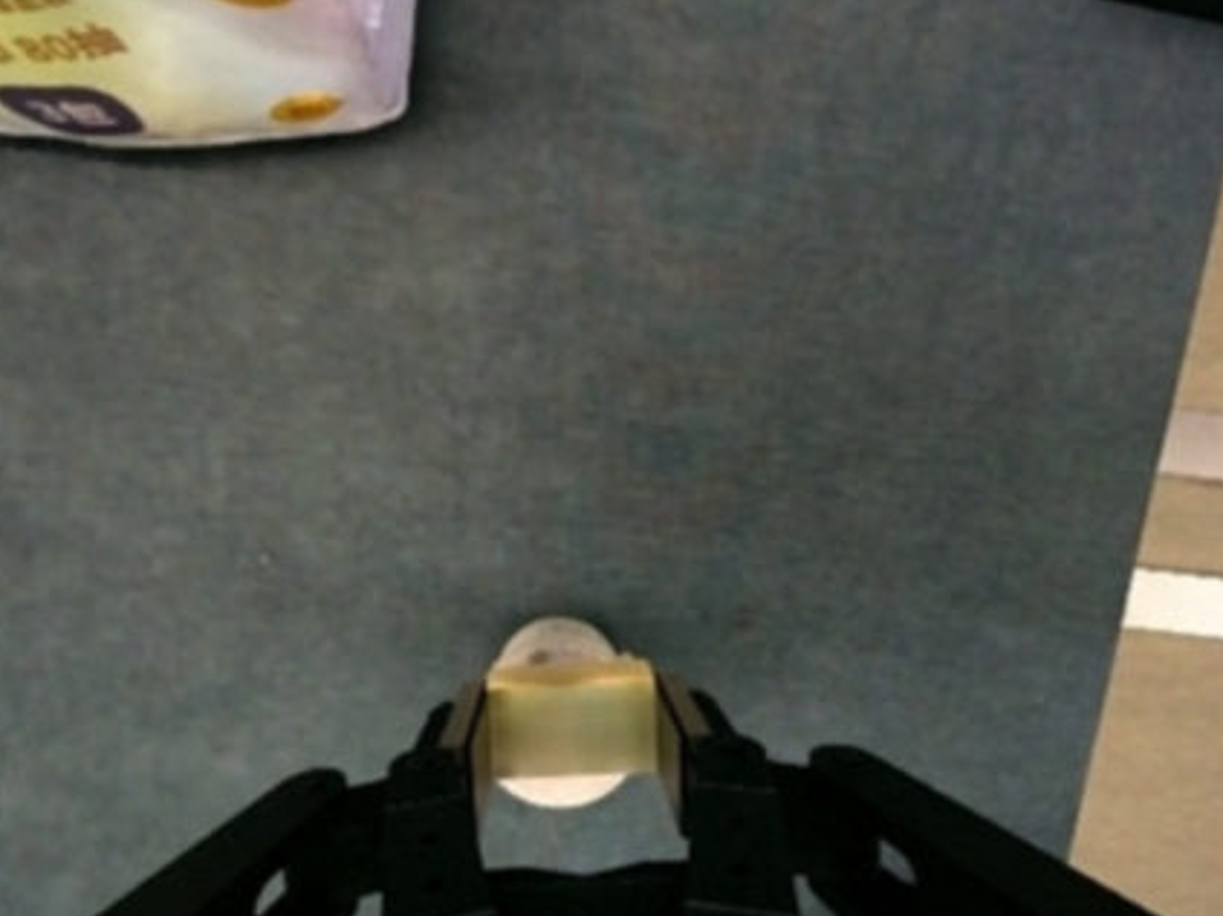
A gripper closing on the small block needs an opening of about 2.8 cm.
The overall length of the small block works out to 4.0 cm.
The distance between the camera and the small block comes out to 14.3 cm.
